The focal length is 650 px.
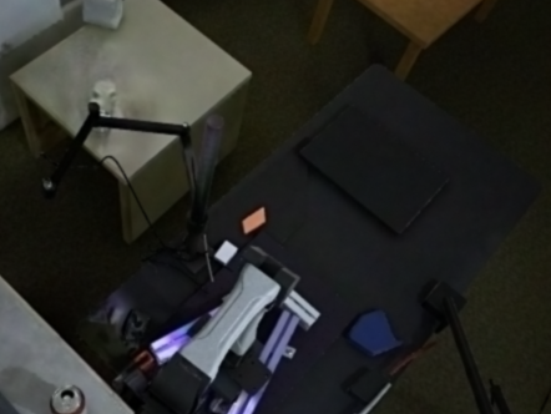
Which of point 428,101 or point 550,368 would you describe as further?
point 550,368

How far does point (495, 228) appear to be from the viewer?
1793 millimetres

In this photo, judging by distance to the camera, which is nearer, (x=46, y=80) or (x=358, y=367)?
(x=358, y=367)

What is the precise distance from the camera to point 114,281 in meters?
2.267

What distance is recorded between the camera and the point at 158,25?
2299 millimetres

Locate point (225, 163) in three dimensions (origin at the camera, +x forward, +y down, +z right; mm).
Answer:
(2606, -172, -203)

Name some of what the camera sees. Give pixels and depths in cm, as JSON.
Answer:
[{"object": "small blue block", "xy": [375, 326], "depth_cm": 155.4}, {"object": "drink can", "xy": [70, 400], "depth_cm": 121.6}, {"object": "laptop computer", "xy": [354, 154], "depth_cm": 179.5}, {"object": "white carton", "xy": [106, 5], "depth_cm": 216.5}]

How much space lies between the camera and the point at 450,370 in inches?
92.86

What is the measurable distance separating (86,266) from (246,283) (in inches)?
55.58

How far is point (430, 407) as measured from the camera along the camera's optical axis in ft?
7.469

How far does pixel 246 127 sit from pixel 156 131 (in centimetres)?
123.0

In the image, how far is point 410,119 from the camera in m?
1.930

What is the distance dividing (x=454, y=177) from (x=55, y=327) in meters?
1.355

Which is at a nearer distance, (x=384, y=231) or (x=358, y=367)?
(x=358, y=367)

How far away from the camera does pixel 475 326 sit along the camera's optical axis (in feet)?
8.099

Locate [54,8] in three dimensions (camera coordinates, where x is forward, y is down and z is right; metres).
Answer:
(2.334, -0.725, -0.806)

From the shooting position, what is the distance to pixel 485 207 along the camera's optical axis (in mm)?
1822

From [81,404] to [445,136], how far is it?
1250 millimetres
